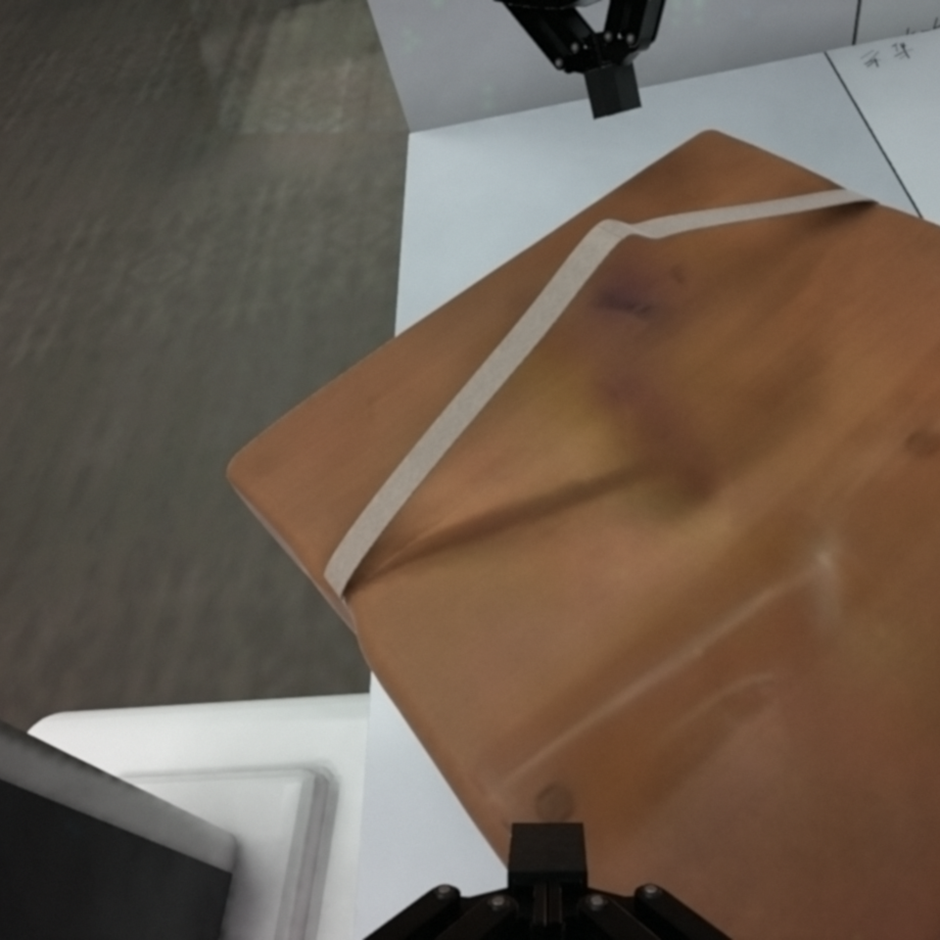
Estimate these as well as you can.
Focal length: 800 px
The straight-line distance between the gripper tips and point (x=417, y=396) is 19 centimetres.
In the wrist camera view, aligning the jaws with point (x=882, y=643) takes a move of 10 centimetres right and 3 centimetres up.
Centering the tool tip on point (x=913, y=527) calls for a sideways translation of 12 centimetres right.
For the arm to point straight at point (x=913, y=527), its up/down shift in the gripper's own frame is 6 centimetres up.
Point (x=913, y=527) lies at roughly 25 centimetres from the camera.
